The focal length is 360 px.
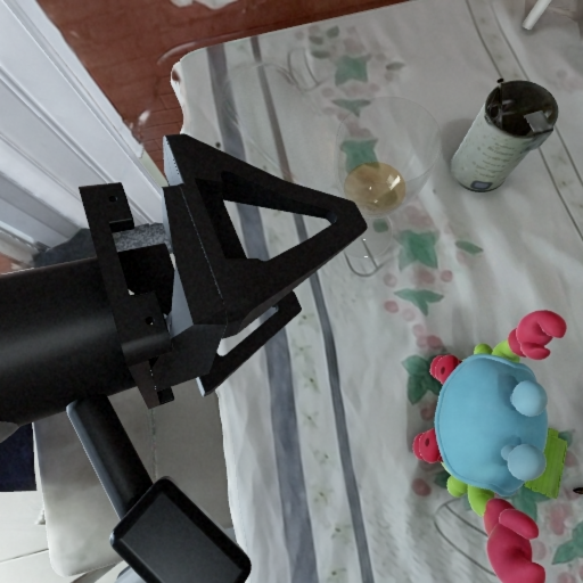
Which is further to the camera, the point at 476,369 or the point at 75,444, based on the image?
the point at 75,444

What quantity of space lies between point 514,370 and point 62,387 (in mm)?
327

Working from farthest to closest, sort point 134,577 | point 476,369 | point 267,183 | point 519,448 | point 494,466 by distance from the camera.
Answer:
point 134,577 > point 476,369 > point 494,466 > point 519,448 > point 267,183

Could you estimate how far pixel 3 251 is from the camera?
1.152m

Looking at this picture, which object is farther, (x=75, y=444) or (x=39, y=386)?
(x=75, y=444)

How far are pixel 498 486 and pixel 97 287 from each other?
1.071 ft

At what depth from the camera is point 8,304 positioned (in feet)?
0.387

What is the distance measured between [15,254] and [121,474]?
54.59 inches

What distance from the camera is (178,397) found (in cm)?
75.2

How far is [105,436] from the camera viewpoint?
0.421 ft

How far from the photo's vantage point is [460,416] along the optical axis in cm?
30.3

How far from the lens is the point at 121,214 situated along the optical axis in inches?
4.64

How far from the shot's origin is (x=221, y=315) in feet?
0.318

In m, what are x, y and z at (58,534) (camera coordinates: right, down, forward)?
(-0.453, 0.473, 0.701)

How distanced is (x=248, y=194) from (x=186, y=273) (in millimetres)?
49

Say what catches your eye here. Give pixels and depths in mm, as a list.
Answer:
- pale green cylindrical container [515, 106]: 401 mm
- clear stemmed glass [378, 133]: 336 mm

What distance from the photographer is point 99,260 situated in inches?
4.31

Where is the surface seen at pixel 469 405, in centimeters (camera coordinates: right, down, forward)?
(14.9, 9.6, 30.0)
